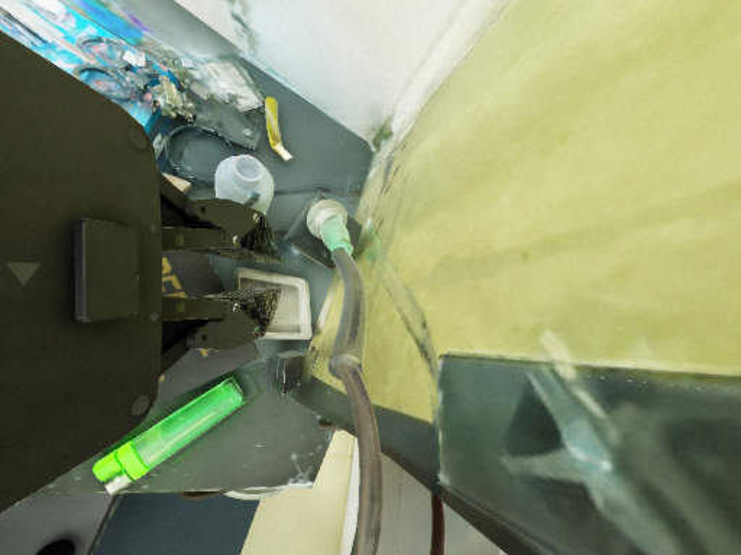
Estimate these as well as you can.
end effector tip to the spot at column 207, row 116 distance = 15.9 cm.
hand lateral shift for the spot at column 181, row 159 = Left: 8.3 cm.
the spot at column 181, row 159 approach-axis distance ahead of gripper = 0.5 cm.
the spot at column 217, row 70 in-plane end effector correction = Left: 7.1 cm, up: 19.2 cm.
forward reach from the jaw tips to the spot at column 217, row 70 = 3.3 cm.
